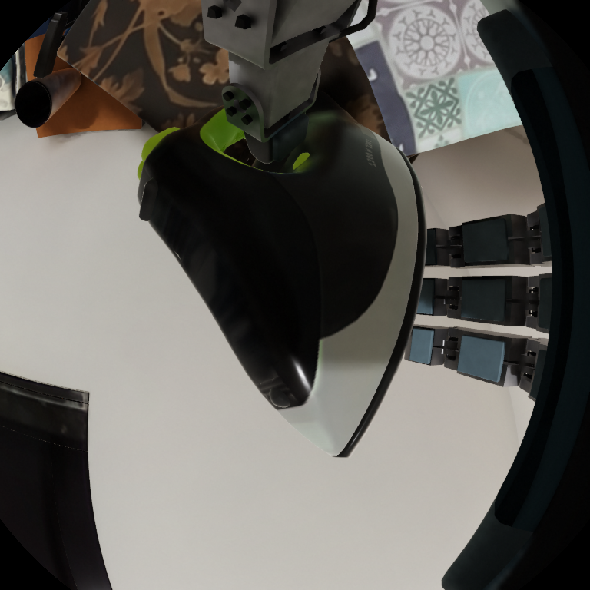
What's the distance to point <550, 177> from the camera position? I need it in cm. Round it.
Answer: It's 3cm away.
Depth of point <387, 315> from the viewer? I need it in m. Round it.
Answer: 0.08m, roughly.
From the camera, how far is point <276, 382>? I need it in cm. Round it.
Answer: 8cm, roughly.
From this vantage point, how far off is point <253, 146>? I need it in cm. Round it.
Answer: 10cm.
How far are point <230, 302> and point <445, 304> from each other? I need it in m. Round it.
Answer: I'd say 0.14m.
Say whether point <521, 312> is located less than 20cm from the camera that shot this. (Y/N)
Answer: Y
